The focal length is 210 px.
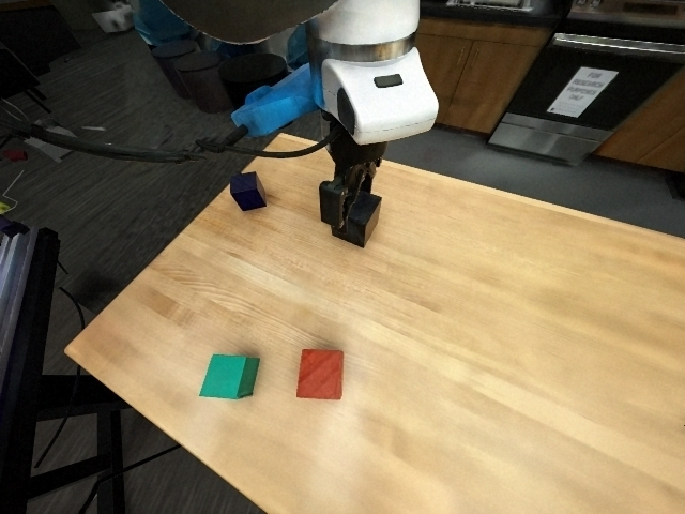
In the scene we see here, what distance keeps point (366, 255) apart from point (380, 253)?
0.083 feet

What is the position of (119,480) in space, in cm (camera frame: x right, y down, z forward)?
(-103.1, 103.1, 94.8)

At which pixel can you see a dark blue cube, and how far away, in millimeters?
(250, 195), 395 millimeters

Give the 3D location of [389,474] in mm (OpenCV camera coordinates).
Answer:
(52, 245, 231)

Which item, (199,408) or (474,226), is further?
(474,226)

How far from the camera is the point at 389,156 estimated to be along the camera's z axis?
2029 mm

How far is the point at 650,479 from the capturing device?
222 millimetres

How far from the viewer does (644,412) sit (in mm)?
248

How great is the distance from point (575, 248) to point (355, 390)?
43.9cm

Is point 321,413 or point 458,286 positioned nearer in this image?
point 321,413

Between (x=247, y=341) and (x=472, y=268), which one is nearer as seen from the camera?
(x=247, y=341)

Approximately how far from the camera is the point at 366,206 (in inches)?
13.06

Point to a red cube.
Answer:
(326, 369)

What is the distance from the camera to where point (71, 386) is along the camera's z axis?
17.66 inches

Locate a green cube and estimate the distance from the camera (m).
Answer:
(225, 369), 0.247 m

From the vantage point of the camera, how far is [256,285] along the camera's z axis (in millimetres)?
346

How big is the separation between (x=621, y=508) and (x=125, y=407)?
974 millimetres

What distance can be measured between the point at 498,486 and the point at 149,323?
50.4 centimetres

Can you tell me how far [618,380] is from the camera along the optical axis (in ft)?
0.868

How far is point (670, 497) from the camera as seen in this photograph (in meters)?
0.215
